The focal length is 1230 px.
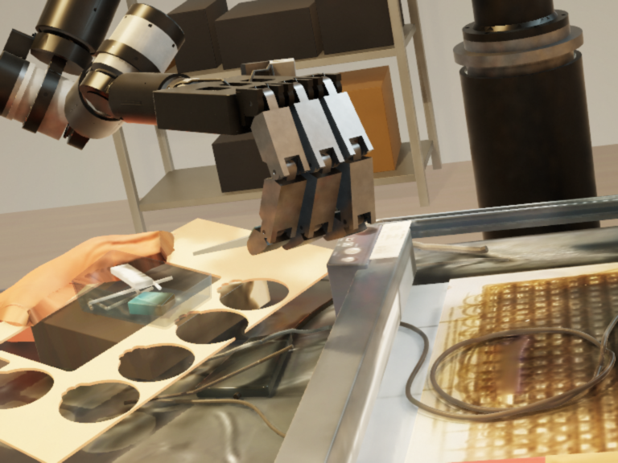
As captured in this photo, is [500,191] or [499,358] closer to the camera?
[499,358]

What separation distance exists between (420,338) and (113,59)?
0.412 m

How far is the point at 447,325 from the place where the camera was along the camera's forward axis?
3.902ft

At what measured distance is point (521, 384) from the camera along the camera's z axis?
41.25 inches

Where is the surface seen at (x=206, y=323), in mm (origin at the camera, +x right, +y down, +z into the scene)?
(-105, 94, 1262)

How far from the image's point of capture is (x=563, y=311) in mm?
1171

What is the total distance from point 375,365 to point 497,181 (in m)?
0.571

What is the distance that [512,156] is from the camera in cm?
155.7

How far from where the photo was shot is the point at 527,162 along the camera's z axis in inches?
61.18

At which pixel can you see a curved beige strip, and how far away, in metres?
(447, 248), 1.383 metres

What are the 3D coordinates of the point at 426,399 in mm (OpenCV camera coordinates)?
(100, 144, 1052)

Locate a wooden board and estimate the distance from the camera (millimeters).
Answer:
(49, 432), 1066 millimeters

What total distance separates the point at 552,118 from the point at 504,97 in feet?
0.216

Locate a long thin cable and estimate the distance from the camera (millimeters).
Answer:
(550, 403), 998 millimeters

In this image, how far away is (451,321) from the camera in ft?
3.920

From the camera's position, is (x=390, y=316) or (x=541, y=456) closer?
(x=541, y=456)

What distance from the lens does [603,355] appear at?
1.046 metres

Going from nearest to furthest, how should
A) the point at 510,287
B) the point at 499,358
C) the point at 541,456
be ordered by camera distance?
the point at 541,456 → the point at 499,358 → the point at 510,287

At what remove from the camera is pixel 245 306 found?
1.310 m

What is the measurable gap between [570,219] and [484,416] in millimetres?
348
